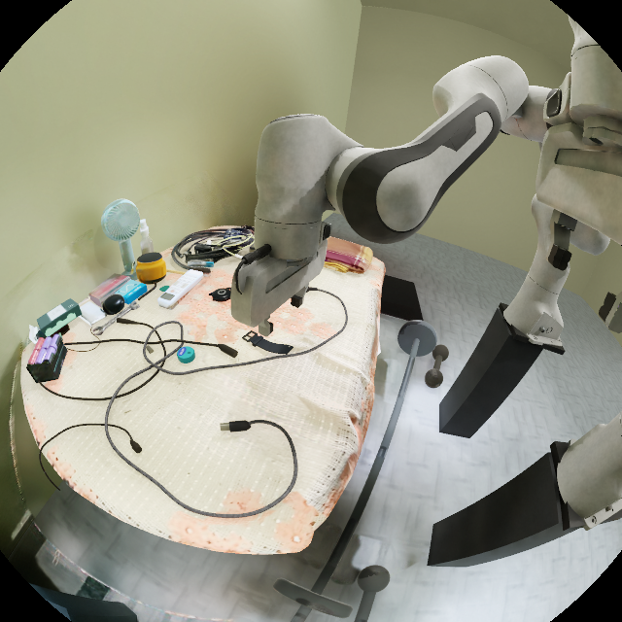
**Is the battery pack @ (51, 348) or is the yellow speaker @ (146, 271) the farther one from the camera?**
yellow speaker

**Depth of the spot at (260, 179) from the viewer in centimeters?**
28.4

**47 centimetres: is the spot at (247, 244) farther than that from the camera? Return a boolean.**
True

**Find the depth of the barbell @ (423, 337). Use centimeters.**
112.9

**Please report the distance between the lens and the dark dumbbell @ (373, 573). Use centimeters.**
41.6

